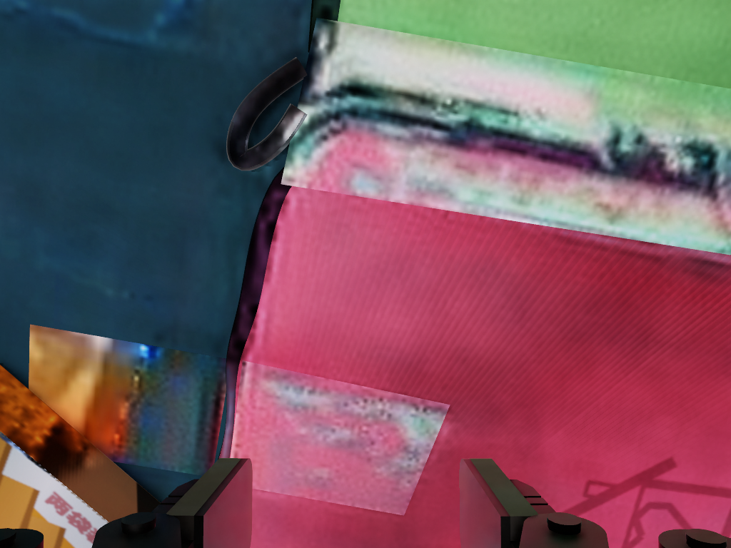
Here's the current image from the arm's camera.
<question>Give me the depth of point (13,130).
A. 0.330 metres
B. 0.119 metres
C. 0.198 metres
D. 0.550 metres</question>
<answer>C. 0.198 metres</answer>
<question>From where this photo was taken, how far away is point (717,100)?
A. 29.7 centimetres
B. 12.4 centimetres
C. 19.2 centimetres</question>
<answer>C. 19.2 centimetres</answer>
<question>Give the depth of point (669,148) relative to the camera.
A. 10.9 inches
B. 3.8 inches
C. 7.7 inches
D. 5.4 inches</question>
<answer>C. 7.7 inches</answer>
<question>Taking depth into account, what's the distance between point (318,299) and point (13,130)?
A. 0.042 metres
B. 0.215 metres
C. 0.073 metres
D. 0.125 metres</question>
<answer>D. 0.125 metres</answer>
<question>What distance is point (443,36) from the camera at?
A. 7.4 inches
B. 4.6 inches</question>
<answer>A. 7.4 inches</answer>
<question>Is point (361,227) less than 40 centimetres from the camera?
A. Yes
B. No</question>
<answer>A. Yes</answer>
